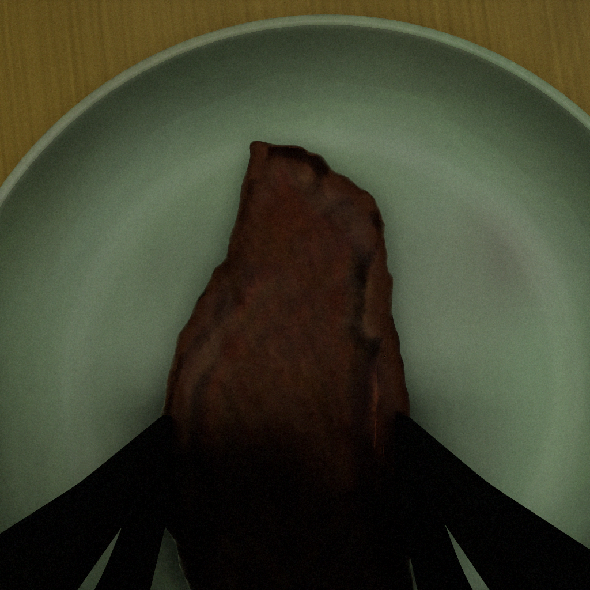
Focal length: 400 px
Q: Measured from the camera, is the point at (190,7) farther than the point at (399,370)? (yes/no)
A: yes
Q: Which is further into the scene, the point at (201,476) or the point at (566,84)? Reply in plain English.
A: Of the point at (201,476) and the point at (566,84), the more remote from the camera is the point at (566,84).
Q: what depth is the point at (228,328) at
In cm, please. Reply in plain English.
A: The camera sees the point at (228,328) at a depth of 10.6 centimeters.
Q: Any idea how far the point at (201,476) is from the point at (566,84) in cm? Reply in plain English.
A: The distance from the point at (201,476) to the point at (566,84) is 17.8 centimeters.
Q: At what distance from the camera does the point at (3,144) appear in cm? Reply in plain English.
A: The range from the camera to the point at (3,144) is 14.1 centimeters.
Q: Can you measure the point at (190,7) to the point at (290,230) in cm? Reply in plain English.
A: The point at (190,7) and the point at (290,230) are 10.1 centimeters apart.
Q: Quick one: depth of the point at (290,230) in cm? Reply in plain English.
A: The point at (290,230) lies at roughly 10.6 centimeters from the camera.
